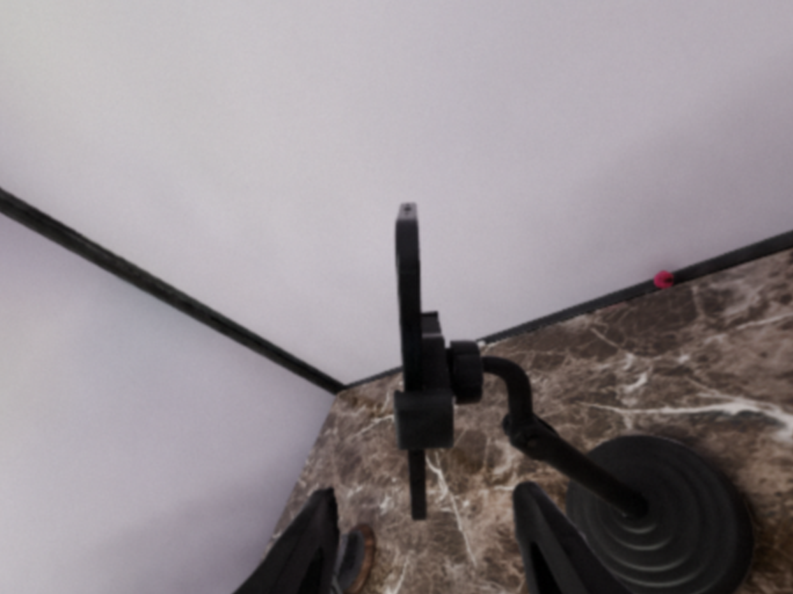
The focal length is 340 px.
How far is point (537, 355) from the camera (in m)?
0.416
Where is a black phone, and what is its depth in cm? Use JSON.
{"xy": [410, 325], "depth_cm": 11.6}
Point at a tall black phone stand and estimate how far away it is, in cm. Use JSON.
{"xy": [695, 521], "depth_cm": 20.8}
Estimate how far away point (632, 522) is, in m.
0.230
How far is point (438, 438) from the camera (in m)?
0.131
